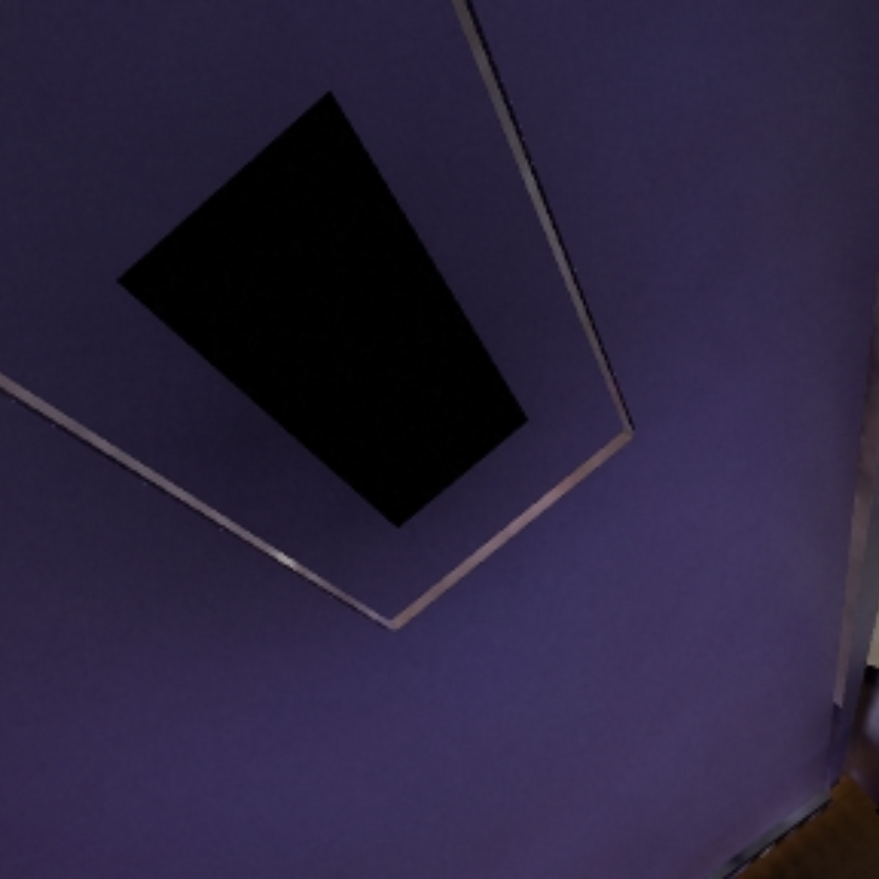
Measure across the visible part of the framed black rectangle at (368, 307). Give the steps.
Real size ≈ 3.7 cm
Endpoints: (259, 405), (430, 253)
Size in pixels = √((430 - 259)² + (405 - 253)²) = 229 px
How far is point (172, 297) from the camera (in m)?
0.071
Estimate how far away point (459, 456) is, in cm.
10.8
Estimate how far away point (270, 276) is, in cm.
7.4
